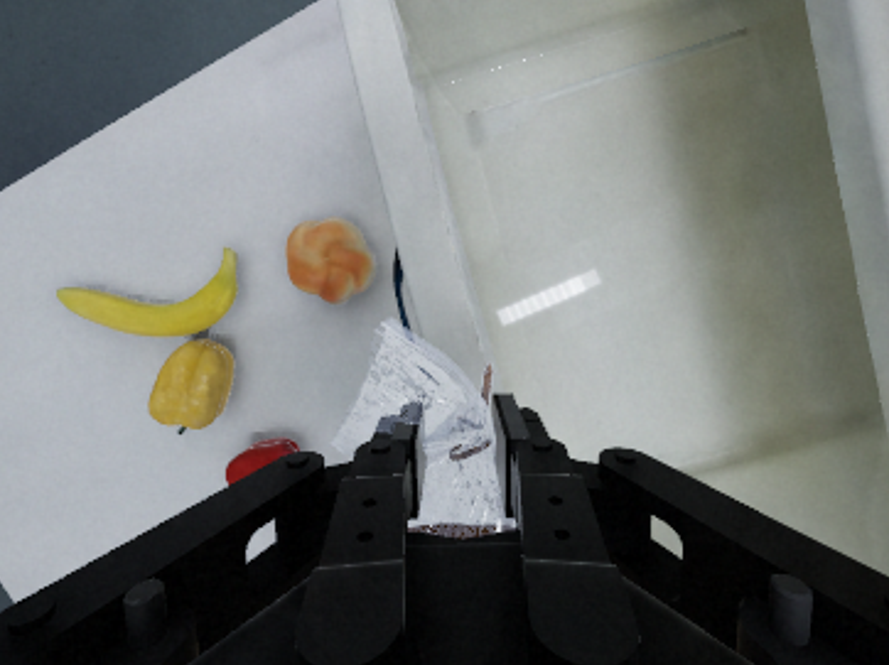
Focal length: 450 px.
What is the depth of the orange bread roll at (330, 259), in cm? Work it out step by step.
Actual size ≈ 9.3 cm
Opposite edges: (330, 215), (330, 303)
Size in the image = 303 − 215 = 88 px
Depth = focal length × actual size ÷ size in the image = 450 × 9.3 ÷ 88 = 47.6 cm
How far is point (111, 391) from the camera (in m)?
0.53
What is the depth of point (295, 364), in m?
0.52
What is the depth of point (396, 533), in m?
0.07
